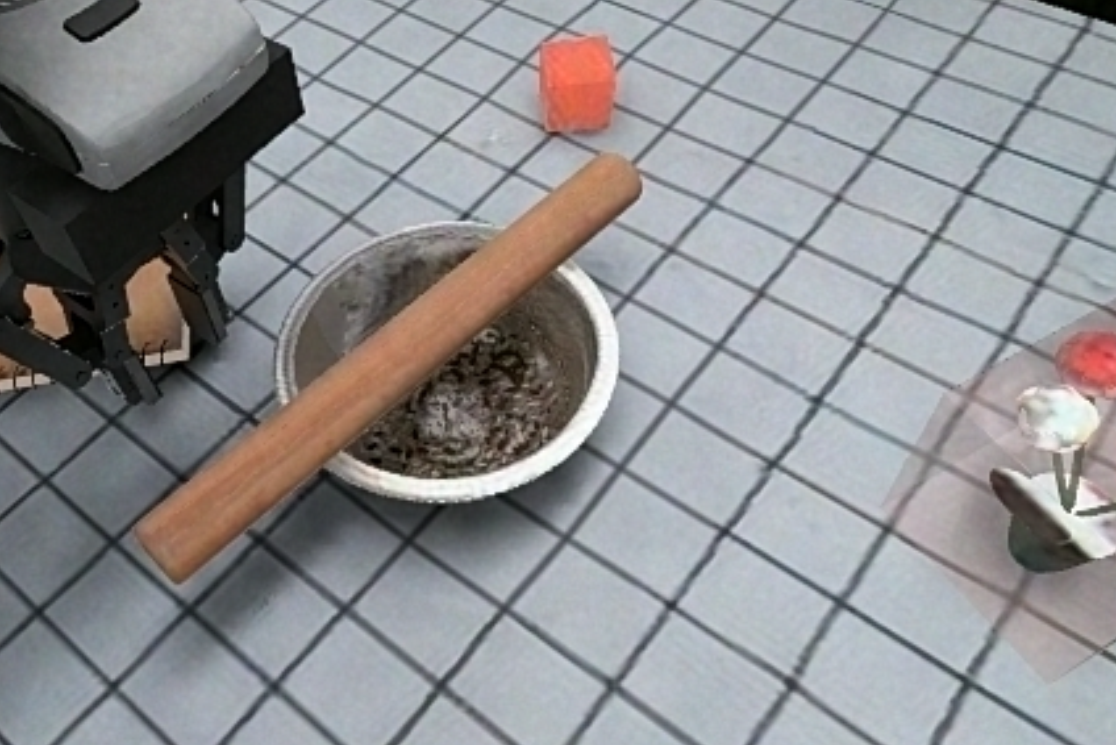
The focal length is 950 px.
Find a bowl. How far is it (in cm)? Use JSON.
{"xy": [588, 375], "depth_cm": 38.5}
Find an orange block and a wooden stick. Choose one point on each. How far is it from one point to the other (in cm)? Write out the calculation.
Orange block: at (588, 101), depth ~ 50.6 cm
Wooden stick: at (430, 335), depth ~ 35.7 cm
Gap across the image ~ 15.4 cm
Depth gap = 50.6 - 35.7 = 14.9 cm
Distance = sqrt(gap across the image**2 + depth gap**2) = sqrt(15.4**2 + 14.9**2) = 21.4 cm
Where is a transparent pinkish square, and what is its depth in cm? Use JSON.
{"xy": [1093, 433], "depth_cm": 30.0}
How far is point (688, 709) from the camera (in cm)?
34.1
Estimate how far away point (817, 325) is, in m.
0.434
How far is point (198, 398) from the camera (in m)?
0.439
